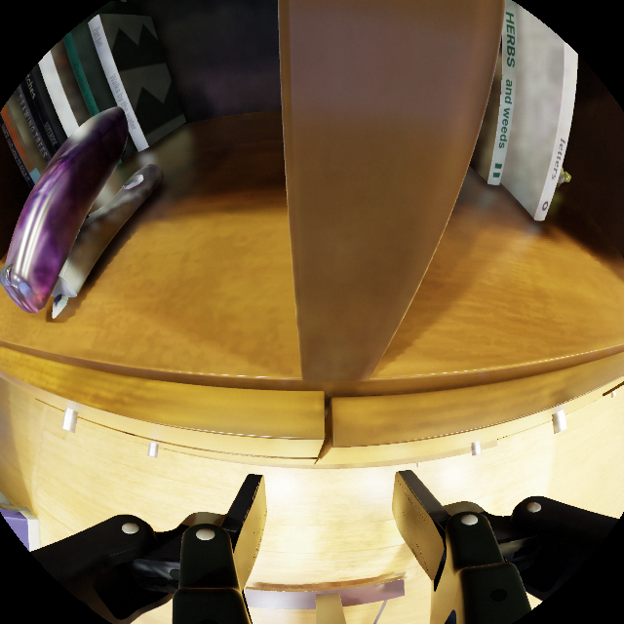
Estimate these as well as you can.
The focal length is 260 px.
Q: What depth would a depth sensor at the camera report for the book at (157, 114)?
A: The photo places the book at (157, 114) at a depth of 204 mm.
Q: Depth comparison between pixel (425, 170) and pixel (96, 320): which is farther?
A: Seen from the camera, of pixel (425, 170) and pixel (96, 320) the further one is pixel (96, 320).
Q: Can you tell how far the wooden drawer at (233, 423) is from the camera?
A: The wooden drawer at (233, 423) sits 68 mm from the camera.
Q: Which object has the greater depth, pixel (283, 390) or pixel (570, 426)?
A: Between pixel (283, 390) and pixel (570, 426), the greater distance from the camera belongs to pixel (570, 426).
